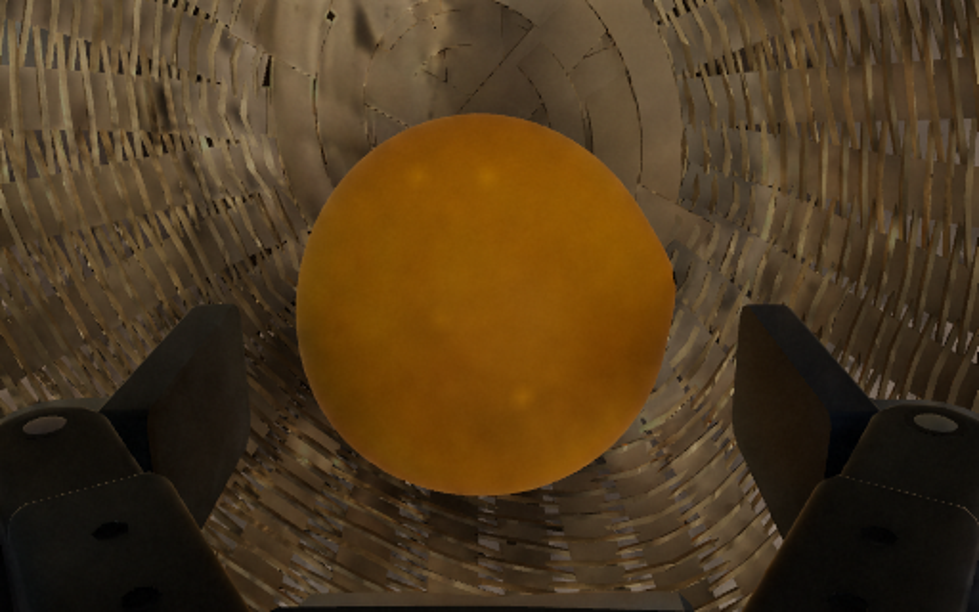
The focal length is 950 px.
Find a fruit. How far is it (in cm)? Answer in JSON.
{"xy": [427, 280], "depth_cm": 12.0}
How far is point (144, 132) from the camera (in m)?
0.16
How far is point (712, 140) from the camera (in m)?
0.16
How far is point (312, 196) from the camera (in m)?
0.17
